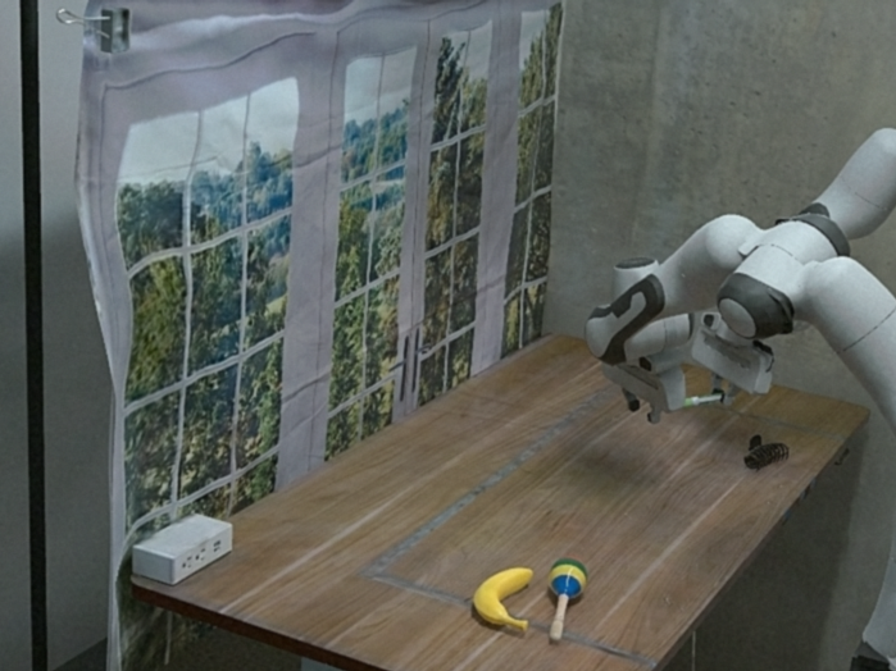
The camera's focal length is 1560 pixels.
The longest side of the white box at [209, 546] is approximately 0.16 m.
In the real scene, the white box at [209, 546] and the yellow banana at [485, 602] are separated by 0.42 m, point to point.
